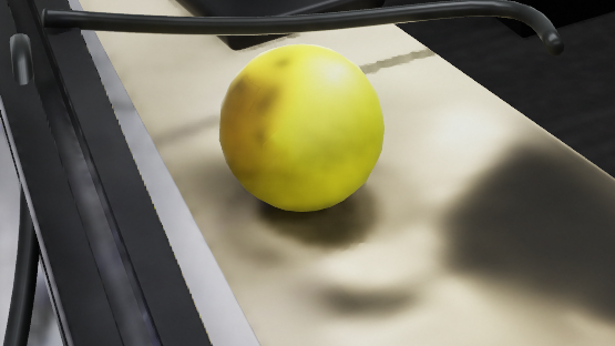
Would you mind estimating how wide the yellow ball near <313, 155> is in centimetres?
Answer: 4.1
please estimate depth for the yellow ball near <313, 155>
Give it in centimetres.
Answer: 38.3
